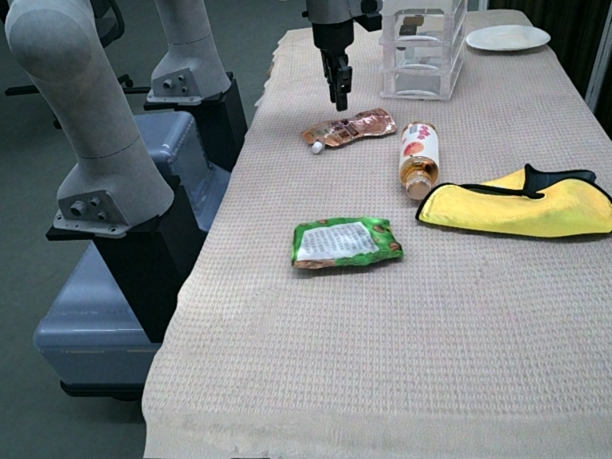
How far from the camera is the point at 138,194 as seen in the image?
83.7 cm

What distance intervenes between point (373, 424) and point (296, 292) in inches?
8.81

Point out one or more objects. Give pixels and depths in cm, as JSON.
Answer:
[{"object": "green snack packet", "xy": [370, 237], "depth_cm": 71.8}, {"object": "white round plate", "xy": [506, 40], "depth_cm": 126.4}, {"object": "brown pouch", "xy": [338, 128], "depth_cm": 100.0}]

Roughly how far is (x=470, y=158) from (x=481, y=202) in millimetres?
188

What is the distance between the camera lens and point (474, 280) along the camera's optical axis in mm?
671

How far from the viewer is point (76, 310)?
1.229m

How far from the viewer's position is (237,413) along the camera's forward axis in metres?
0.566

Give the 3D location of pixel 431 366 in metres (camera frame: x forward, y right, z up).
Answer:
(0.579, 0.151, -0.166)

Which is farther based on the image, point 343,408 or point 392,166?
point 392,166

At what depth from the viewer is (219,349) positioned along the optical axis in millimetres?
640

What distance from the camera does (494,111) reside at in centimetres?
100.5

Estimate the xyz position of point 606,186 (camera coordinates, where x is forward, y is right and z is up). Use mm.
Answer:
(783, 491, 71)

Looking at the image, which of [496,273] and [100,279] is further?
[100,279]

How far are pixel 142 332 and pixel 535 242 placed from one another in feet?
2.869

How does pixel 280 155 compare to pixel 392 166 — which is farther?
pixel 280 155

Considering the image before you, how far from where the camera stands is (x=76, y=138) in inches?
29.89

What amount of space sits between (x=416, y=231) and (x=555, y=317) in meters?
0.236

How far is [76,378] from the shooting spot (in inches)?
49.75
